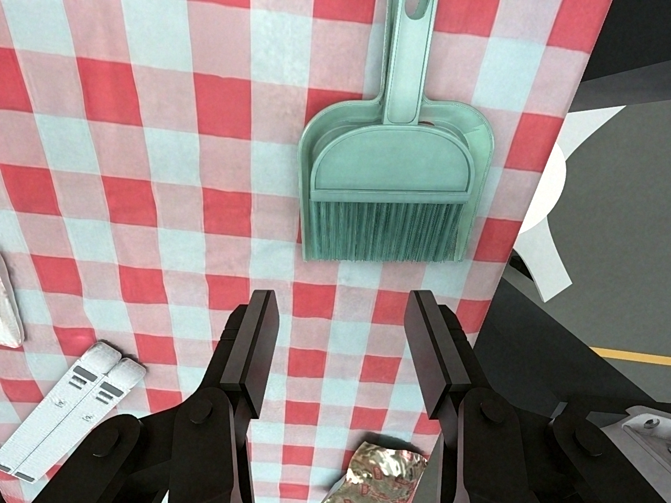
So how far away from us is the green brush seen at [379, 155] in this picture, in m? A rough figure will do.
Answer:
~0.18 meters
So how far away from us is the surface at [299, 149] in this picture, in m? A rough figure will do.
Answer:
~0.18 meters
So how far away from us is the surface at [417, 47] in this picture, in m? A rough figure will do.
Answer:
~0.15 meters
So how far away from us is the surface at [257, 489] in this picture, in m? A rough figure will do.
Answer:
~0.38 meters
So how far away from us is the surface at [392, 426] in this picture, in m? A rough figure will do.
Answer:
~0.33 meters
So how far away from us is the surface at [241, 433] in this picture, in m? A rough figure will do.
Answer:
~0.07 meters
